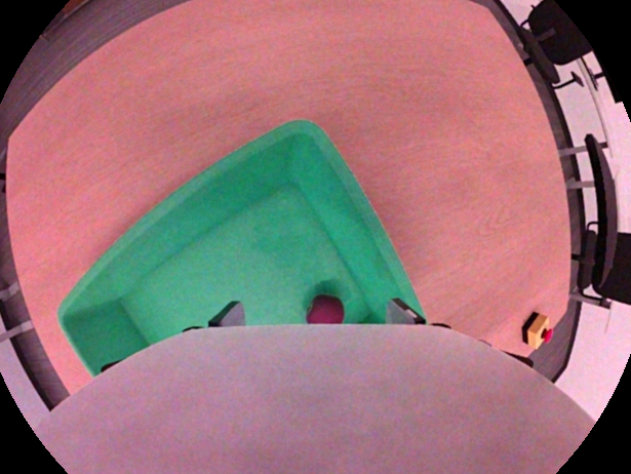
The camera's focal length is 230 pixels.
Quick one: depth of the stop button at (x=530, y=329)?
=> 0.391 meters
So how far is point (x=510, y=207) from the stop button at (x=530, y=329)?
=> 0.334 meters
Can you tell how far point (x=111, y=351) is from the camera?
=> 0.216 meters
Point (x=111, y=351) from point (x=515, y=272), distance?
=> 0.788 meters
